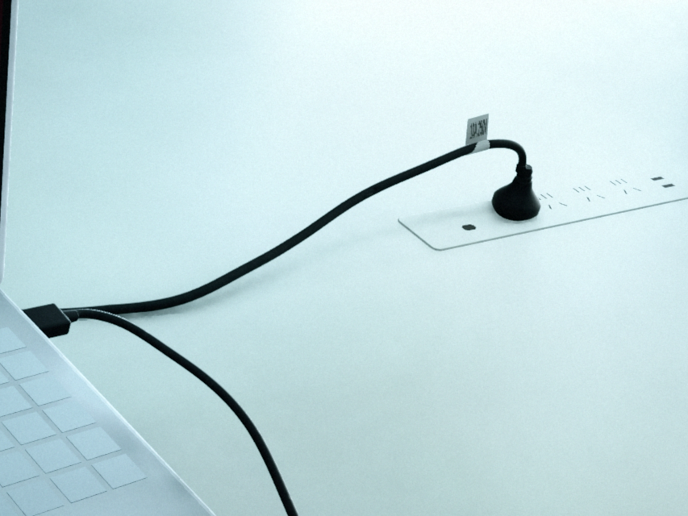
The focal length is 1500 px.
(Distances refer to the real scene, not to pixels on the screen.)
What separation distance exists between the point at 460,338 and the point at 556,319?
80 mm

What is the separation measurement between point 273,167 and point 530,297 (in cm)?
21.5

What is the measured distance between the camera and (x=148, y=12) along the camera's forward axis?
4.225 feet

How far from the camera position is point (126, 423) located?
23.59 inches

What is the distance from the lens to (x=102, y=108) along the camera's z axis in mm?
1110

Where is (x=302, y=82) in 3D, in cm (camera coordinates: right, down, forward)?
(-3.4, -14.3, 122.4)

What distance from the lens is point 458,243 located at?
1037 mm

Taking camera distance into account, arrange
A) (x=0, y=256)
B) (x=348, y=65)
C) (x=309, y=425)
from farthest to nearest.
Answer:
1. (x=348, y=65)
2. (x=309, y=425)
3. (x=0, y=256)

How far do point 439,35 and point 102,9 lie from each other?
312 mm

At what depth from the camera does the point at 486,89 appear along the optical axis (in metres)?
1.292

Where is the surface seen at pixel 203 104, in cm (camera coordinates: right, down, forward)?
(-10.8, -11.8, 115.1)

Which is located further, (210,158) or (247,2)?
(247,2)

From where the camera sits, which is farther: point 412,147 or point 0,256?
point 412,147

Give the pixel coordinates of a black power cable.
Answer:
(477, 139)

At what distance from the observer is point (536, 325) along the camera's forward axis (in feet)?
3.165

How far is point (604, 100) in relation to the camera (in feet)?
4.343

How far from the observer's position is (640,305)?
3.328 feet

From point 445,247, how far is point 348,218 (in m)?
0.070
